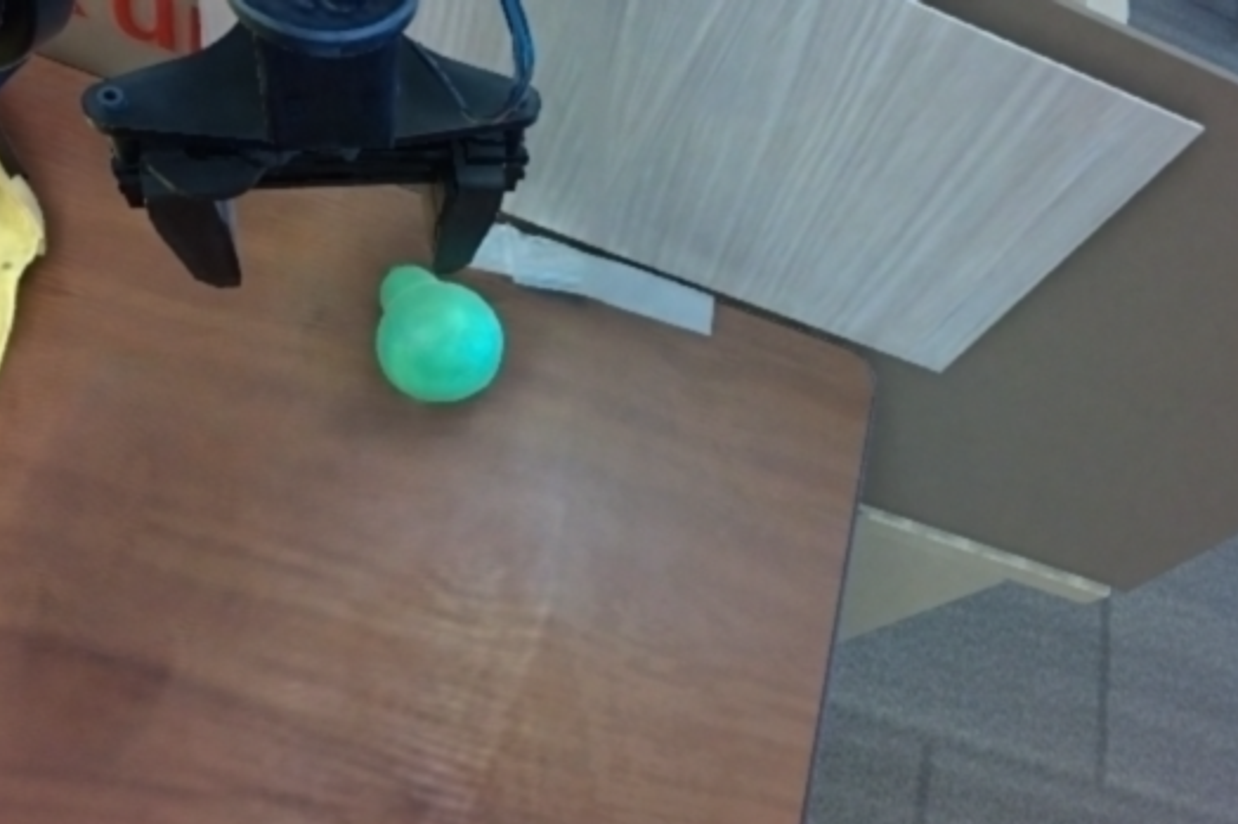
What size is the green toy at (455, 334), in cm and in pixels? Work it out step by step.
Actual size ≈ 3.9 cm
Endpoints: (378, 334), (500, 334)
Apparent size = 500 - 378 = 122 px
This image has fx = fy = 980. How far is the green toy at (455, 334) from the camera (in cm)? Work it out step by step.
Depth = focal length × actual size / apparent size = 980 × 3.9 / 122 = 31.3 cm
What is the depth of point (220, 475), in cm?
31.8
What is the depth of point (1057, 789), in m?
1.219
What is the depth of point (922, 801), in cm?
116.4
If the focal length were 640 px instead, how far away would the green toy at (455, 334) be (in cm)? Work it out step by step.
Depth = focal length × actual size / apparent size = 640 × 3.9 / 122 = 20.5 cm
